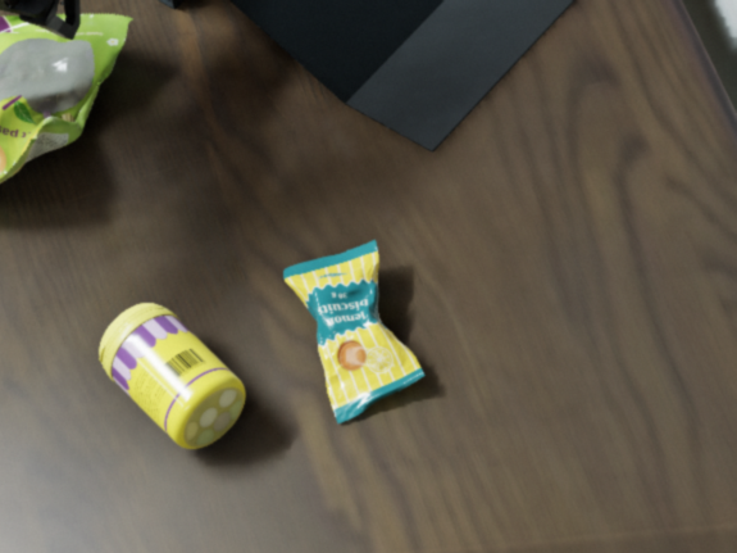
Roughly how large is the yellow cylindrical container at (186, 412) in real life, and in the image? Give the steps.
Real size ≈ 10.3 cm
Opposite edges: (115, 318), (227, 430)
Size in the image = √((227 - 115)² + (430 - 318)²) = 158 px
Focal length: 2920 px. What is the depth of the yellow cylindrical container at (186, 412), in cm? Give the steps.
Depth = focal length × real size / size in the image = 2920 × 10.3 / 158 = 190.4 cm
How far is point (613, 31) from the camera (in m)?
2.04
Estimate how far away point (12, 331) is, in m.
1.98
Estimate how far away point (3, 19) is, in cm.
210.4
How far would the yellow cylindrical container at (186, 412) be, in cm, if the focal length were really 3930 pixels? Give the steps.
Depth = focal length × real size / size in the image = 3930 × 10.3 / 158 = 256.2 cm
